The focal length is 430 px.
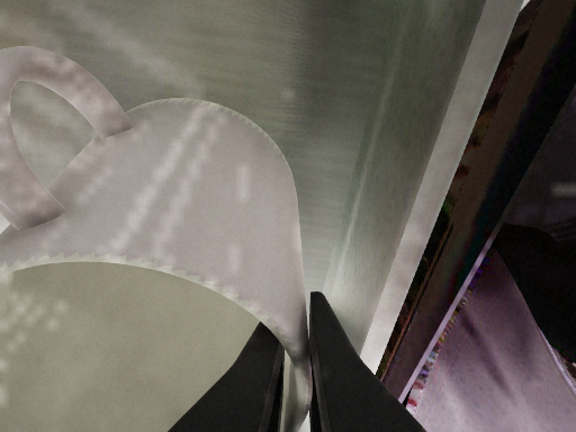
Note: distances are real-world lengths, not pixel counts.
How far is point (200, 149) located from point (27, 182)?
45 mm

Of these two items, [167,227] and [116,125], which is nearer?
[167,227]

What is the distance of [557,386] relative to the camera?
17.11 inches

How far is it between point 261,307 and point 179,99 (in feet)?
0.30

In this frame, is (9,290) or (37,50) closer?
(37,50)

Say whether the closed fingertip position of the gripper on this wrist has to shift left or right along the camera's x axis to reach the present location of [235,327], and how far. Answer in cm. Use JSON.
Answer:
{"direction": "left", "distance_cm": 2.2}

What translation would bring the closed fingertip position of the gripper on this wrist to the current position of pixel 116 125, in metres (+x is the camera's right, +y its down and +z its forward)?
(-0.051, -0.051, 0.005)

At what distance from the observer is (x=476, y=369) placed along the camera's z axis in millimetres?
429

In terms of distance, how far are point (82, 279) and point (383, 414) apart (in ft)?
0.40

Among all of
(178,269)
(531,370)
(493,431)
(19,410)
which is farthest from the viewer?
(531,370)

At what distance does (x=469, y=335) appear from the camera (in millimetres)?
458

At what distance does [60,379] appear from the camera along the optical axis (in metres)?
0.13

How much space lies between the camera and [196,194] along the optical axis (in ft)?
0.32

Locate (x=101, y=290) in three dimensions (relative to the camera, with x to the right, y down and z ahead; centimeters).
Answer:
(-6.8, 2.7, 15.7)

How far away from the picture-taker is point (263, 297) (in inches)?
3.30

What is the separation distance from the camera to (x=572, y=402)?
422mm

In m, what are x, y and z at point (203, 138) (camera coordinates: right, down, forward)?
(-0.024, -0.022, 0.121)

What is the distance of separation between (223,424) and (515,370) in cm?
45.7

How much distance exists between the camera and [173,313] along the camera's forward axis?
0.17m

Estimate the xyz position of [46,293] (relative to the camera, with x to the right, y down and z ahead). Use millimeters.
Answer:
(-74, 24, 132)

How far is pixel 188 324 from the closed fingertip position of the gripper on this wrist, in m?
0.07

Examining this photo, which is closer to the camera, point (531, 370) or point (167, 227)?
point (167, 227)

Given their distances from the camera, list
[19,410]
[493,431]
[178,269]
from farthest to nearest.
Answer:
[493,431] > [19,410] > [178,269]

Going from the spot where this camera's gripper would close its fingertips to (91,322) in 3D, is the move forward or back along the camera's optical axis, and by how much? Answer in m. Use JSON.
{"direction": "forward", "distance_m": 0.030}

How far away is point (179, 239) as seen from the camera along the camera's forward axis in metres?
0.08

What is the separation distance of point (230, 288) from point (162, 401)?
0.261 feet

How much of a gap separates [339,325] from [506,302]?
482mm
